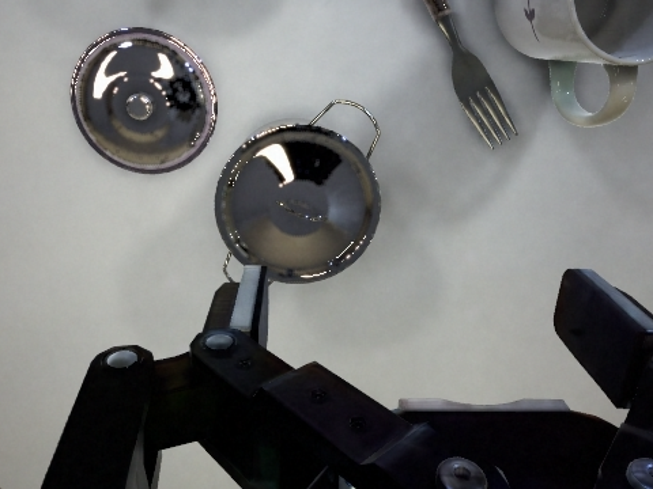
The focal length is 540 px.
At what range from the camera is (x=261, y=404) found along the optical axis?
9.1 cm

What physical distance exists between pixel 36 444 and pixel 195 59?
0.340 m

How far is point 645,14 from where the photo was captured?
32.2cm

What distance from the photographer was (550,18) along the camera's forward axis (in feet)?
0.956

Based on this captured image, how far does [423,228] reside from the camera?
40.9 cm

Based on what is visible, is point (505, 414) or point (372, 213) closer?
point (505, 414)

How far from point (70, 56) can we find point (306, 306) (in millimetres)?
238

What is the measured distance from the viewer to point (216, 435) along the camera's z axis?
11.2cm

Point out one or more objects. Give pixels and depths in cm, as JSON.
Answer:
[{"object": "silver lid", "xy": [114, 106], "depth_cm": 34.6}, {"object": "utensil", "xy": [475, 82], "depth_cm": 37.2}]

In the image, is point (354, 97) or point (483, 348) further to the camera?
point (483, 348)

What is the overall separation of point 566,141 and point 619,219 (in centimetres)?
8.0

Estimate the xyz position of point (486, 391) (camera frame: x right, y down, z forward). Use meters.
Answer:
(0.137, 0.127, 0.468)

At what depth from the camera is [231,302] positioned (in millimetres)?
137

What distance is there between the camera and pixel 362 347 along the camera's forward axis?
1.448 feet

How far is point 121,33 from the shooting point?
13.46 inches

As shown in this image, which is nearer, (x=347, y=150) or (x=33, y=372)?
(x=347, y=150)

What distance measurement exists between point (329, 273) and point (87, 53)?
0.209 meters

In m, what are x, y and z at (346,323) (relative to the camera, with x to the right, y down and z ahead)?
(0.016, 0.063, 0.433)
